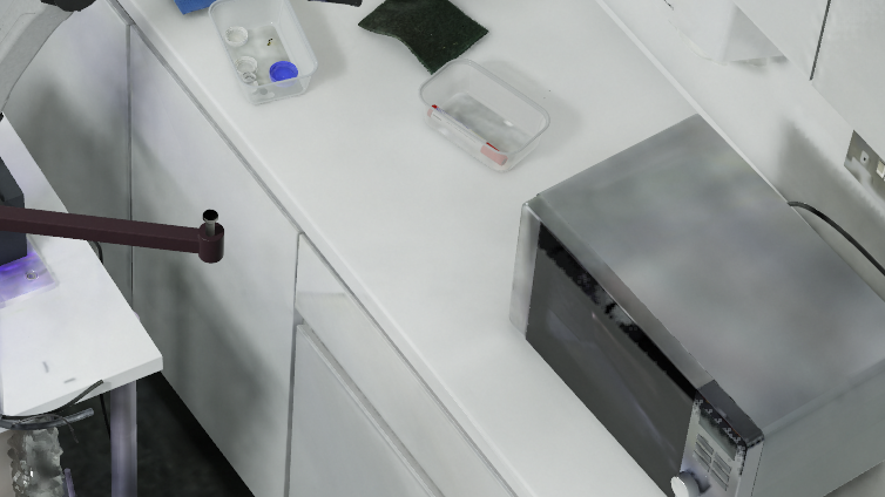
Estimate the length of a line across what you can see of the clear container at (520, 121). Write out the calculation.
True span ≈ 17.6 cm
Opposite edges: (428, 78), (534, 148)
Apparent span = √((534 - 428)² + (148 - 78)²) = 127 px
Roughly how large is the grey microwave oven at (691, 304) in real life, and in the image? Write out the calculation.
True span ≈ 51.7 cm
Opposite edges: (575, 174), (848, 480)
Apparent span = √((848 - 575)² + (480 - 174)²) = 410 px
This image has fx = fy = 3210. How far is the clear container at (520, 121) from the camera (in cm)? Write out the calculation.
Depth = focal length × true span / apparent span = 3210 × 17.6 / 127 = 444.9 cm
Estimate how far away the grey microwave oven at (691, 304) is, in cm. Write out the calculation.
Depth = focal length × true span / apparent span = 3210 × 51.7 / 410 = 404.8 cm
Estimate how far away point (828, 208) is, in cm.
429.7
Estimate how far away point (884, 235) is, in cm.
420.5
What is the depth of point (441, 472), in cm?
429.0
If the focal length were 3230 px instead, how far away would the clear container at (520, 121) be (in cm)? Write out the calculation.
Depth = focal length × true span / apparent span = 3230 × 17.6 / 127 = 447.6 cm
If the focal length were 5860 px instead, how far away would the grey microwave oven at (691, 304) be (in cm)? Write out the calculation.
Depth = focal length × true span / apparent span = 5860 × 51.7 / 410 = 738.9 cm
